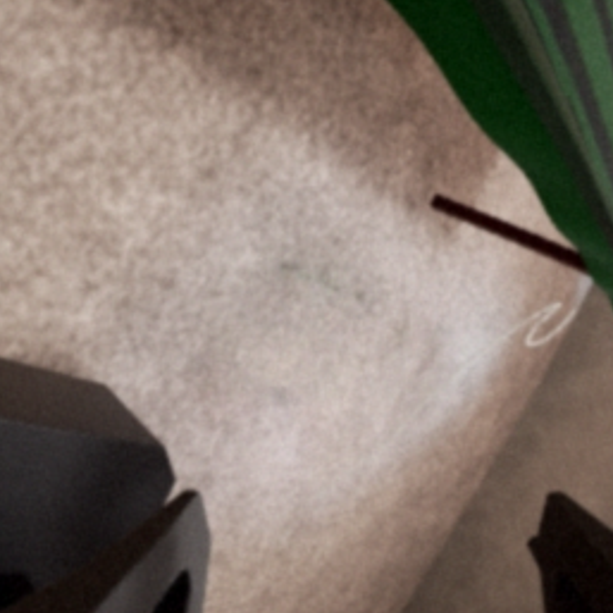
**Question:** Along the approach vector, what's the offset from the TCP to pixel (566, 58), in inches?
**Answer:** About 15 in along the axis.

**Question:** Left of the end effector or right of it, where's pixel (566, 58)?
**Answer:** The answer is right.

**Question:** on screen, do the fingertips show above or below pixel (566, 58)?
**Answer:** The fingertips appear below pixel (566, 58) in the image.

